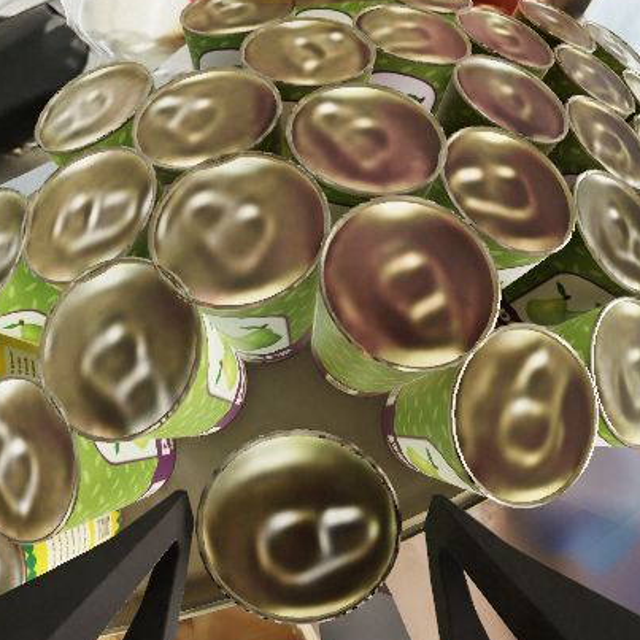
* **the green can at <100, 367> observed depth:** 10cm.
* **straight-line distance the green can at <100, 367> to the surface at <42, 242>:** 6cm.
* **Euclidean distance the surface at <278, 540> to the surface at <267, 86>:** 16cm.
